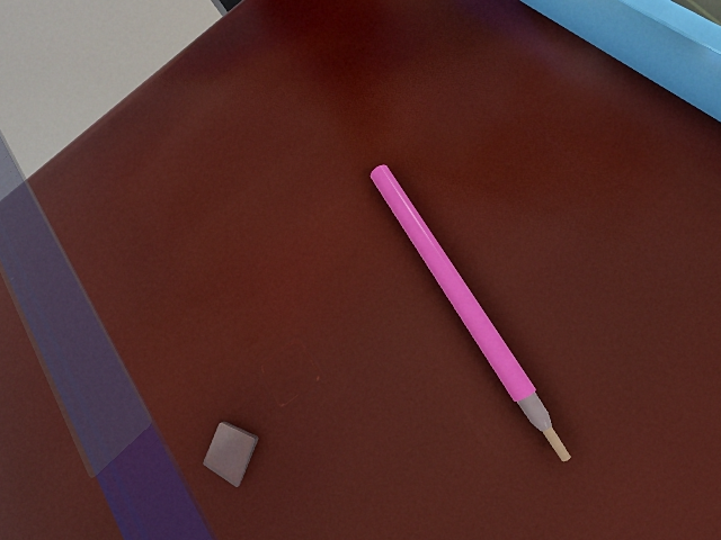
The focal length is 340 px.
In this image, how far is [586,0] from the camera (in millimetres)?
108

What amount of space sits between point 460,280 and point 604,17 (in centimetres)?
9.9

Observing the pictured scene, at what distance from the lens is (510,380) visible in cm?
9.6

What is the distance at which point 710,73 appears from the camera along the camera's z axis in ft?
0.30

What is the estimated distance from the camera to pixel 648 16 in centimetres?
9.6

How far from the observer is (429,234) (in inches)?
4.47

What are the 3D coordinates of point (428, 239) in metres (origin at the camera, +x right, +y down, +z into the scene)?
(0.024, -0.010, 0.112)

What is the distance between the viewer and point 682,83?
10.1 centimetres

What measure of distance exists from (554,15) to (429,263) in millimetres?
105

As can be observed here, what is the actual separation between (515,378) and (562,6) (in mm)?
130

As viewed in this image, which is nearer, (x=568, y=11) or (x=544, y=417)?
(x=544, y=417)

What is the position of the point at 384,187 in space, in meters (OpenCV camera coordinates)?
(0.010, -0.029, 0.121)

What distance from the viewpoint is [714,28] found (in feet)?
0.29

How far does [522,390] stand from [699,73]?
0.358ft

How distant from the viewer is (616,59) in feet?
0.37

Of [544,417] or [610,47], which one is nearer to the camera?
[544,417]
